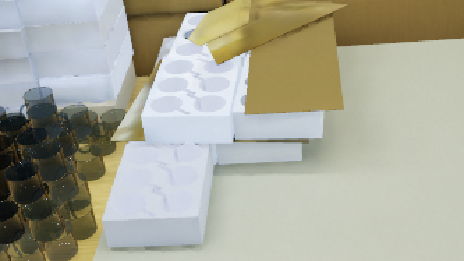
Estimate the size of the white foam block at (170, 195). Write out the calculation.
Actual span: about 15.8 cm
Edge pixels: (110, 194), (208, 196)
Span in the image = sqrt((208 - 110)^2 + (196 - 194)^2) = 98 px
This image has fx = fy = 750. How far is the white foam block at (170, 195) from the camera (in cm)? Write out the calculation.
Depth = focal length * actual span / span in the image = 750 * 15.8 / 98 = 120.9 cm
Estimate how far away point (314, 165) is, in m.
1.317
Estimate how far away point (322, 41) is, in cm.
145.9
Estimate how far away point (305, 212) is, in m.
1.210
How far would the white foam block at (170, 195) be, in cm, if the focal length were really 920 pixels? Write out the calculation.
Depth = focal length * actual span / span in the image = 920 * 15.8 / 98 = 148.3 cm
